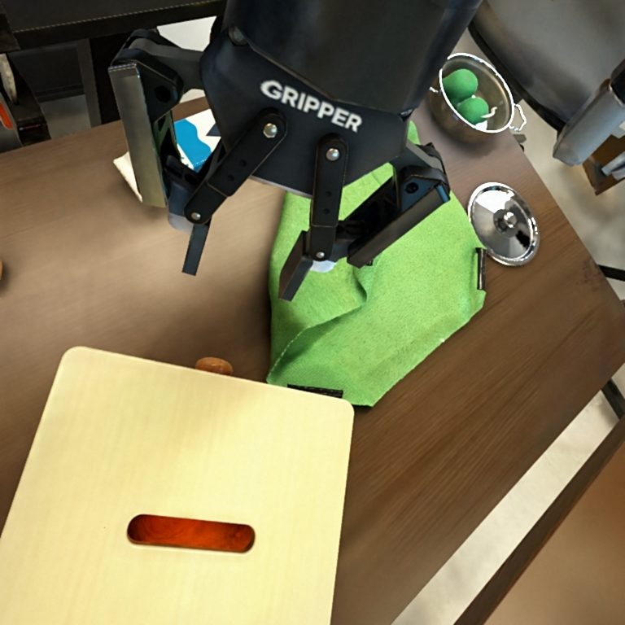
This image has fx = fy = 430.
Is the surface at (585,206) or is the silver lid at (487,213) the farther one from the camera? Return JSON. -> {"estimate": "surface at (585,206)"}
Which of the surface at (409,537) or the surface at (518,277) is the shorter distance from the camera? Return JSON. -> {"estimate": "surface at (409,537)"}
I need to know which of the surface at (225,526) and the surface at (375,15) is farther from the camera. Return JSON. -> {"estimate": "surface at (225,526)"}
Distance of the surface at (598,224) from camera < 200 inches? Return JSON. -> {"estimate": true}
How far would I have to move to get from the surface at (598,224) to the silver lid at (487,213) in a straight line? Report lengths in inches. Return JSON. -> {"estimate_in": 61.0}
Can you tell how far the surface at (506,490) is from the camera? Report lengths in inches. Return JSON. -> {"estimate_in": 15.4}
